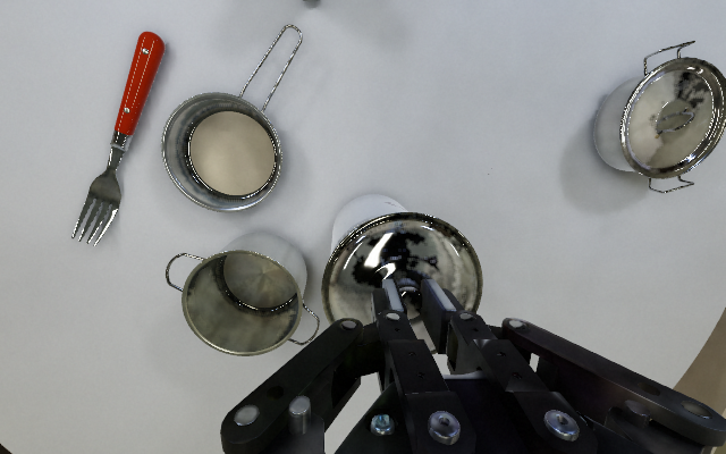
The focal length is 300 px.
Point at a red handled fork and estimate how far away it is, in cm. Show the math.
Pixel: (146, 41)
Edges: (88, 243), (158, 35)
Span in pixels = sqrt((158 - 88)**2 + (243 - 35)**2) = 219 px
True span ~ 19.4 cm
Distance from the camera = focal length * true span / span in pixels = 300 * 19.4 / 219 = 26.6 cm
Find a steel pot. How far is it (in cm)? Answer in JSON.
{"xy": [259, 284], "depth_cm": 31.5}
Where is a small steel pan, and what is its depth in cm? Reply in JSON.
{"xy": [211, 161], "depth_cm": 28.2}
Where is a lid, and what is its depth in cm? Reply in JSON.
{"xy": [659, 115], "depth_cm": 26.0}
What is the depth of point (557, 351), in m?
0.103
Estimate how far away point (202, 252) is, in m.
0.303
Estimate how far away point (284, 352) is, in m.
0.339
